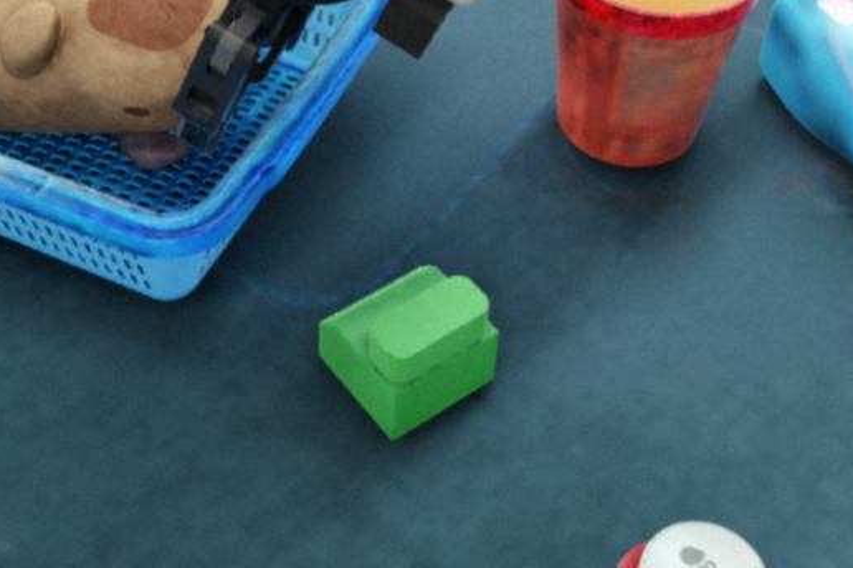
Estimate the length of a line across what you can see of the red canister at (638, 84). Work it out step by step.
Real size ≈ 8.6 cm
Opposite edges: (557, 68), (710, 98)
Size in the image = sqrt((710 - 557)^2 + (98 - 68)^2) = 156 px
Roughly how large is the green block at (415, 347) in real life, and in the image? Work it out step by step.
Real size ≈ 6.5 cm
Opposite edges: (379, 289), (451, 404)
Size in the image = sqrt((451 - 379)^2 + (404 - 289)^2) = 136 px
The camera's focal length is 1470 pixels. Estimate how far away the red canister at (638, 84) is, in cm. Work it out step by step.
Distance = focal length * real size / size in the image = 1470 * 8.6 / 156 = 81.0 cm
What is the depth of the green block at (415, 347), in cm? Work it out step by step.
Distance = focal length * real size / size in the image = 1470 * 6.5 / 136 = 70.3 cm
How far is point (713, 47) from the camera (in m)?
0.773
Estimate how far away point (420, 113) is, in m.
0.863
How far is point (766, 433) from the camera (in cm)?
71.3
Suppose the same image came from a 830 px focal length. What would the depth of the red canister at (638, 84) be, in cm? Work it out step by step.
Distance = focal length * real size / size in the image = 830 * 8.6 / 156 = 45.8 cm
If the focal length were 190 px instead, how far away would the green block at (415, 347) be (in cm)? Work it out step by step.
Distance = focal length * real size / size in the image = 190 * 6.5 / 136 = 9.1 cm
